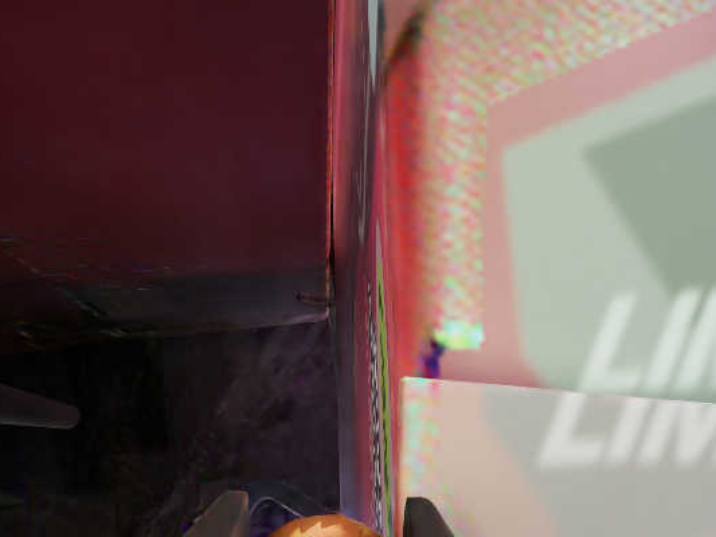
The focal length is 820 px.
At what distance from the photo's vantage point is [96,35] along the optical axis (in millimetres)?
301

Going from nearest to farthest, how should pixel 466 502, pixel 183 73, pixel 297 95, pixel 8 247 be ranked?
pixel 466 502, pixel 183 73, pixel 297 95, pixel 8 247

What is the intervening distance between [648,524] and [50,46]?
267 mm

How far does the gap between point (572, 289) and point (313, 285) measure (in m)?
0.623

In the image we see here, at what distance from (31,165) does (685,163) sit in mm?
347

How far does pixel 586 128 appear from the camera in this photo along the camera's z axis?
0.490ft

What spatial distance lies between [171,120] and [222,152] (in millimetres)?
48

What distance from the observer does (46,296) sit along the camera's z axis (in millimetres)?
685

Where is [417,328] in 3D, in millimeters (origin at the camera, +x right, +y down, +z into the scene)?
(10, 10, 140)

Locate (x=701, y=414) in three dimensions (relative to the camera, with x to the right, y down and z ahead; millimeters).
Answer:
(55, 24, 132)

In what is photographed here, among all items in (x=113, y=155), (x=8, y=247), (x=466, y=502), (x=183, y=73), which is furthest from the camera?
(x=8, y=247)

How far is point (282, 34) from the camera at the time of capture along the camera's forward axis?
315 mm

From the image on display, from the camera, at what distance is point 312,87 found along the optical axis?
0.363 meters

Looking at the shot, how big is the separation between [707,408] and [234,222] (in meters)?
0.436

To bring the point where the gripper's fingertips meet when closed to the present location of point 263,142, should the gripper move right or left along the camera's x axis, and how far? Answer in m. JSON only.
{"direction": "left", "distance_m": 0.043}

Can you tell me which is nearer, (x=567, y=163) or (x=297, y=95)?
(x=567, y=163)

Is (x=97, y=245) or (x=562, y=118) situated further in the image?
(x=97, y=245)

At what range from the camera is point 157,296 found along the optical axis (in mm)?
732

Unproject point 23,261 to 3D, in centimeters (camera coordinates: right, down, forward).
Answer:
(-23.3, -0.5, 57.7)

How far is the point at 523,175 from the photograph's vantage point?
147 mm

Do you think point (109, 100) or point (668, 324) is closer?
point (668, 324)

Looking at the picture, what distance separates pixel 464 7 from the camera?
0.505 feet

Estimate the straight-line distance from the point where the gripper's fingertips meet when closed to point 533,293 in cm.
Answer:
5.7

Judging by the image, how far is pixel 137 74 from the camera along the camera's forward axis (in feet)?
1.093

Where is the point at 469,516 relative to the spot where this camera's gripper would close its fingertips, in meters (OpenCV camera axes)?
(0.022, 0.004, 0.020)

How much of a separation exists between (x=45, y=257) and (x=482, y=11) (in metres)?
0.485
